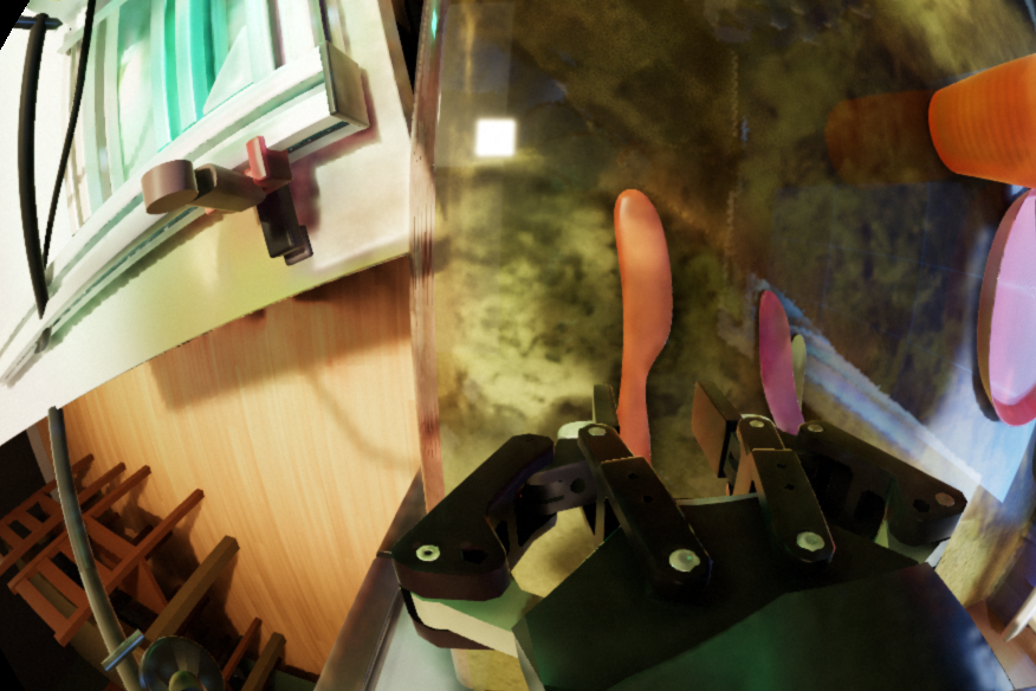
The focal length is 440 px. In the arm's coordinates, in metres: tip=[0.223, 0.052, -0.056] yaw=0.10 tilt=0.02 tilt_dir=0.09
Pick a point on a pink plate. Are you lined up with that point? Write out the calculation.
Pink plate: pixel (1020, 343)
Going straight down, the gripper lands at: (636, 375)
Error right in the picture ≈ 0.320 m
Error up in the picture ≈ 0.009 m
Picture right, in the arm's axes = (cos(yaw), sin(yaw)) = (cos(0.10), sin(0.10)) = (0.995, 0.100)
Picture up, in the arm's axes = (-sin(yaw), cos(yaw)) = (-0.100, 0.995)
Move = error right * picture right + error up * picture up = 0.320 * (0.995, 0.100) + 0.009 * (-0.100, 0.995) = (0.318, 0.041) m
Target = tip + move = (0.223, 0.052) + (0.318, 0.041) = (0.541, 0.093) m
Distance to move = sqrt(0.318^2 + 0.041^2) = 0.321 m
Lined up (within 0.02 m)? 0.321 >= 0.02, so no
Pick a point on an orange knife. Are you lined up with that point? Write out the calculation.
Orange knife: pixel (641, 264)
Going straight down, the gripper lands at: (636, 375)
Error right in the picture ≈ 0.001 m
Error up in the picture ≈ 0.052 m
Picture right, in the arm's axes = (cos(yaw), sin(yaw)) = (cos(0.10), sin(0.10)) = (0.995, 0.100)
Picture up, in the arm's axes = (-sin(yaw), cos(yaw)) = (-0.100, 0.995)
Move = error right * picture right + error up * picture up = 0.001 * (0.995, 0.100) + 0.052 * (-0.100, 0.995) = (-0.004, 0.052) m
Target = tip + move = (0.223, 0.052) + (-0.004, 0.052) = (0.219, 0.104) m
Distance to move = sqrt((-0.004)^2 + 0.052^2) = 0.052 m
Lined up (within 0.02 m)? 0.052 >= 0.02, so no
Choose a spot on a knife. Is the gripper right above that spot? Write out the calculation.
Knife: pixel (775, 342)
Going straight down, the gripper lands at: (636, 375)
Error right in the picture ≈ 0.071 m
Error up in the picture ≈ 0.015 m
Picture right, in the arm's axes = (cos(yaw), sin(yaw)) = (cos(0.10), sin(0.10)) = (0.995, 0.100)
Picture up, in the arm's axes = (-sin(yaw), cos(yaw)) = (-0.100, 0.995)
Move = error right * picture right + error up * picture up = 0.071 * (0.995, 0.100) + 0.015 * (-0.100, 0.995) = (0.069, 0.022) m
Target = tip + move = (0.223, 0.052) + (0.069, 0.022) = (0.292, 0.074) m
Distance to move = sqrt(0.069^2 + 0.022^2) = 0.072 m
Lined up (within 0.02 m)? 0.072 >= 0.02, so no
